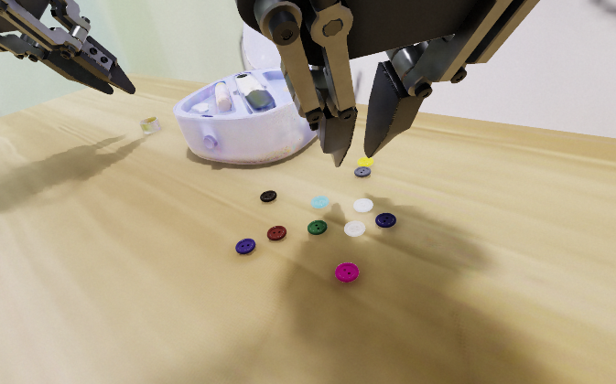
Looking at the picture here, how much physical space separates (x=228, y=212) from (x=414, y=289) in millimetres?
126

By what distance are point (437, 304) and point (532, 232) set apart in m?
0.065

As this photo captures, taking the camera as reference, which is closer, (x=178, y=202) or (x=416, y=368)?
(x=416, y=368)

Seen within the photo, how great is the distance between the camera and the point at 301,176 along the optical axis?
0.243m

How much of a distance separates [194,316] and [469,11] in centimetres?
16.0

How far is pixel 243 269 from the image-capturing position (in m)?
0.178

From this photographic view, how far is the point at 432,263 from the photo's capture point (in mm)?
159

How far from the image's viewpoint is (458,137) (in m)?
0.250

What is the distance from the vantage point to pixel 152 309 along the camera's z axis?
0.166 meters

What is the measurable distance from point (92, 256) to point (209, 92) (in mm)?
180

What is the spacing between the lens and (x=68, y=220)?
0.249m

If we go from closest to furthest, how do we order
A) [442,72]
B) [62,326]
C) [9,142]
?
[442,72]
[62,326]
[9,142]

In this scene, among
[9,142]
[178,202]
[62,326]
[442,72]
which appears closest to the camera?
[442,72]

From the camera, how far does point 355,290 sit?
154 mm

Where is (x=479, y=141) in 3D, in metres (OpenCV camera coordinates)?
(0.121, -0.036, 0.241)

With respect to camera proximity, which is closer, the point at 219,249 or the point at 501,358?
the point at 501,358

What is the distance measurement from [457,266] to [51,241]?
0.251m

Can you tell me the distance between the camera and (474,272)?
0.150m

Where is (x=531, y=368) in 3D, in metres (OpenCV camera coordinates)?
(0.076, 0.060, 0.115)

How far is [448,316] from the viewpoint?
0.135 meters

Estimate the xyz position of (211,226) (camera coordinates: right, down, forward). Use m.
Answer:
(-0.060, 0.022, 0.213)

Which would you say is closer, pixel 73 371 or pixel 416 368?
pixel 416 368

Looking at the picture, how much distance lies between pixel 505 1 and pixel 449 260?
106mm
